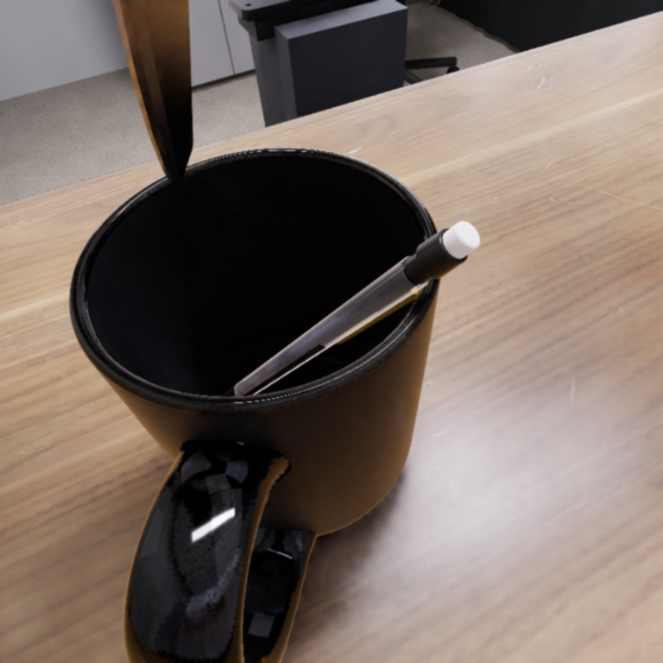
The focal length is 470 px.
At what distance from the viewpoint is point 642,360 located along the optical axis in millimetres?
216

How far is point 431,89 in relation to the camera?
0.39 m

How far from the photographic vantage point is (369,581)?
0.549 ft

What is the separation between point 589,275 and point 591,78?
0.757 feet

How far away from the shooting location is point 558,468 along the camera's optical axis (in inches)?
7.41

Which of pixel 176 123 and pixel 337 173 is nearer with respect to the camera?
pixel 176 123

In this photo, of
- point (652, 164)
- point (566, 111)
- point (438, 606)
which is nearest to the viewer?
point (438, 606)

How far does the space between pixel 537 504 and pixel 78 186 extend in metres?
0.34

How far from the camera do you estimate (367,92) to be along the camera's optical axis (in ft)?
1.80

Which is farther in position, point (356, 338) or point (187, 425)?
point (356, 338)

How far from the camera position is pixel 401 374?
0.11 metres

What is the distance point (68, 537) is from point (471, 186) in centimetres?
28.7

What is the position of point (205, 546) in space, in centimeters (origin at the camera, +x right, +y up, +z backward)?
(-2.3, -3.8, -8.3)

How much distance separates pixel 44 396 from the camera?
0.22 m

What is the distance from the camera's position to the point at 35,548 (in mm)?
181

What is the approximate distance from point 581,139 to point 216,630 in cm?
36.6

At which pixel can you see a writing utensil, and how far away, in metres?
(454, 243), 0.086 metres

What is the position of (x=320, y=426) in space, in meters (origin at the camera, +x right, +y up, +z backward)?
(-0.002, -0.020, -0.100)
